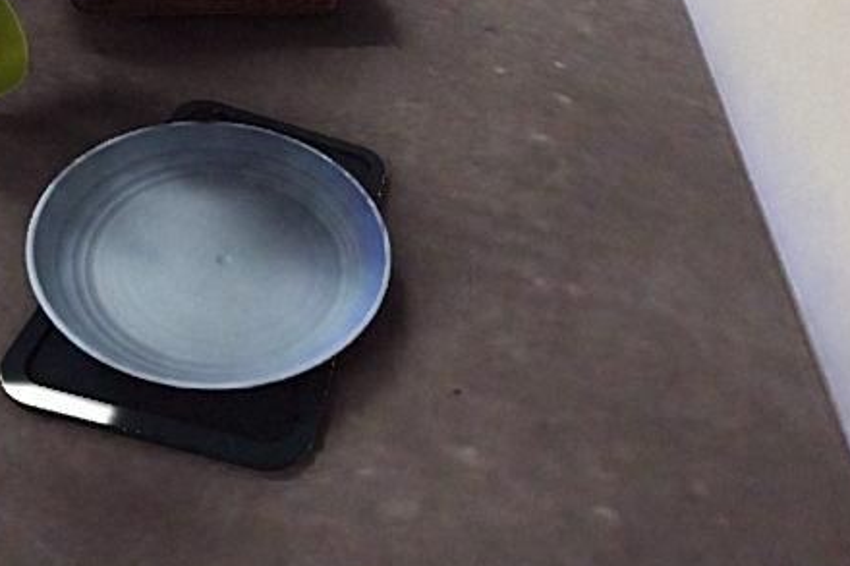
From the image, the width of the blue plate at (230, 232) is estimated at 199 mm.
